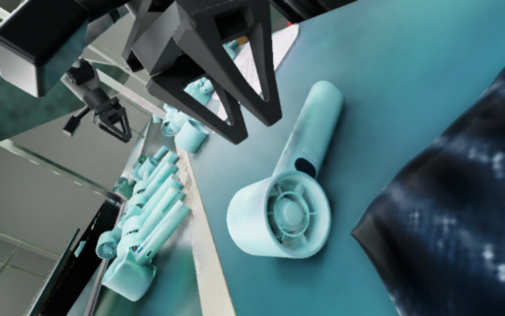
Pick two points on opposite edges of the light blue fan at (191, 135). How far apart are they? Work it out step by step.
Physical size ≈ 5.2 cm
Edge pixels: (181, 129), (203, 143)
Apparent size = sqrt((203 - 181)^2 + (143 - 129)^2) = 26 px
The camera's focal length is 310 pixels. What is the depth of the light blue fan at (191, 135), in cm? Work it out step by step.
Depth = focal length * physical size / apparent size = 310 * 5.2 / 26 = 62.0 cm
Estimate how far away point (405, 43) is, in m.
0.24
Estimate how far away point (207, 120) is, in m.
0.23
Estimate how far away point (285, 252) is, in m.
0.18
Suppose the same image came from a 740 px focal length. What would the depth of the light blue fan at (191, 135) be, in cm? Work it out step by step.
Depth = focal length * physical size / apparent size = 740 * 5.2 / 26 = 148.0 cm
